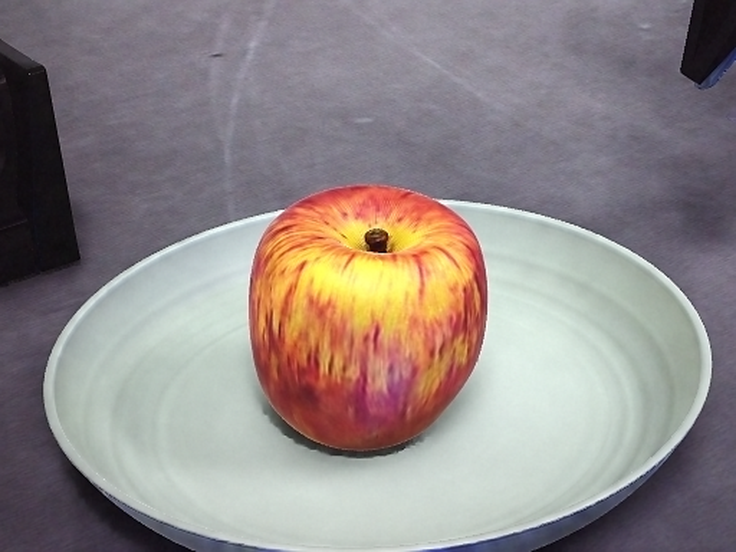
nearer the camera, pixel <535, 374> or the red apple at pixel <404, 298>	The red apple at pixel <404, 298>.
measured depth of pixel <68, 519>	40.3 cm.
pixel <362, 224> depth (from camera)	41.5 cm.
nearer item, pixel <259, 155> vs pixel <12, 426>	Pixel <12, 426>.
